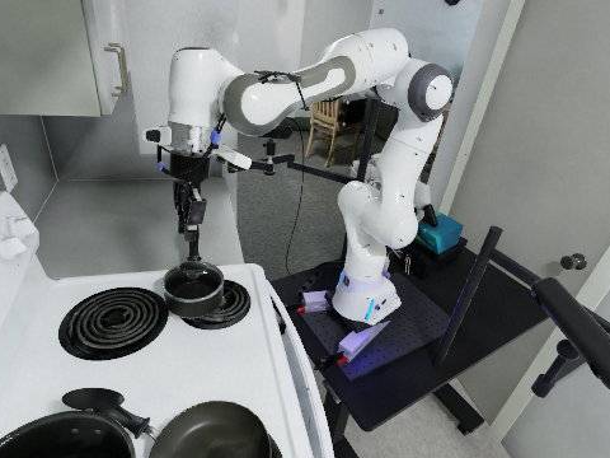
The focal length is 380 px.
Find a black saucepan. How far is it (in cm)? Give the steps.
Location: (211, 303)
Endpoints: (166, 306), (221, 301)
Size in pixels = √((221 − 166)² + (306 − 301)²) = 55 px
Real size ≈ 12.9 cm
Depth = focal length × real size ÷ size in pixels = 380 × 12.9 ÷ 55 = 89.1 cm
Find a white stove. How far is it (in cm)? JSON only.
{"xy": [322, 421], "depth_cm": 82.5}
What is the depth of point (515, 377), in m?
1.633
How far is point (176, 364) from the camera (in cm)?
83.5
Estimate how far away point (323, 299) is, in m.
1.221
